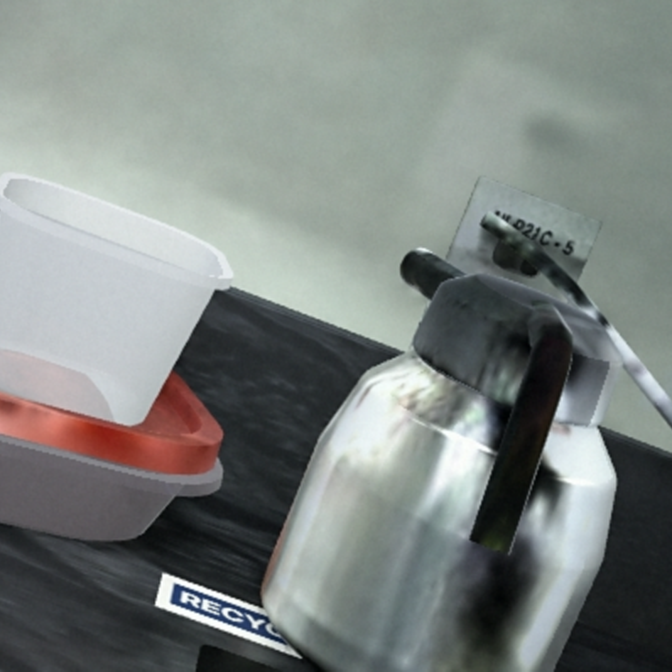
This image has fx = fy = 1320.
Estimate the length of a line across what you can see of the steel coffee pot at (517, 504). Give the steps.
Real size ≈ 12.2 cm
Edges: (319, 437), (604, 551)
Size in pixels = √((604 - 319)² + (551 - 437)²) = 307 px
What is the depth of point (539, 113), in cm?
67.8
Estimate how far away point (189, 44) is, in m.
0.673
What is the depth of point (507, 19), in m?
0.670
